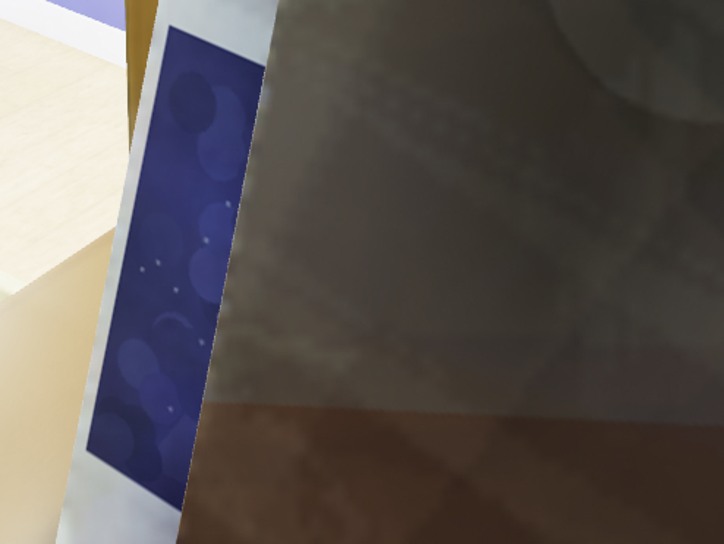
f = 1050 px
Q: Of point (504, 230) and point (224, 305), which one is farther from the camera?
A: point (224, 305)
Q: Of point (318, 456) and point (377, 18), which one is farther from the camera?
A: point (318, 456)
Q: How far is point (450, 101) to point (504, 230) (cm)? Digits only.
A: 2.0
